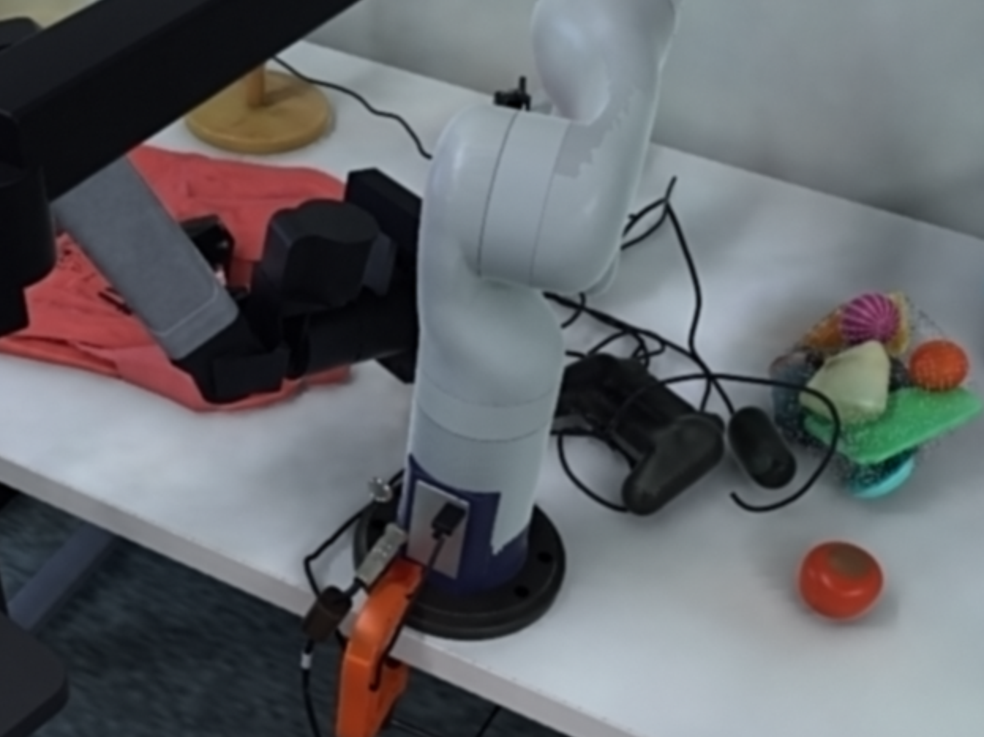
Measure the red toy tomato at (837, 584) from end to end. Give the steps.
True size ≈ 5.6 cm
Opposite edges: (822, 615), (857, 546)
Apparent size = √((857 - 822)² + (615 - 546)²) = 77 px
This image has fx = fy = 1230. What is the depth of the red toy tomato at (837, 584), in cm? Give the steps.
Depth = focal length × true size / apparent size = 1230 × 5.6 / 77 = 89.5 cm
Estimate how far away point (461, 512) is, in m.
0.80
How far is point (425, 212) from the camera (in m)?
0.68
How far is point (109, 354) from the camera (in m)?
1.02
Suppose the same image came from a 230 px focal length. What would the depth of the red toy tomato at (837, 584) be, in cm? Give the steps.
Depth = focal length × true size / apparent size = 230 × 5.6 / 77 = 16.7 cm
